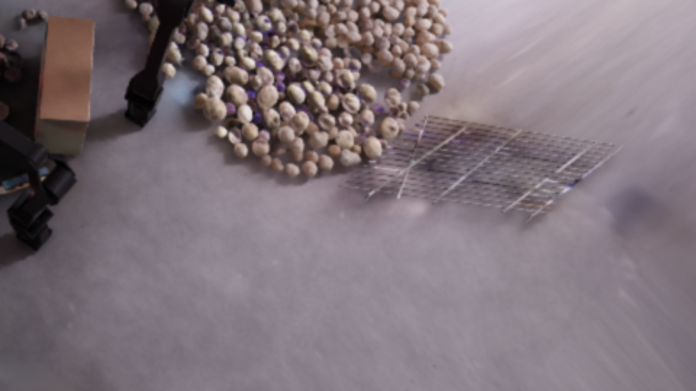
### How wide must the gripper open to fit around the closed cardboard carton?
Somewhere near 0.13 metres.

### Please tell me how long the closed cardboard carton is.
0.37 metres end to end.

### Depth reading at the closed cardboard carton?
It's about 2.22 metres away.

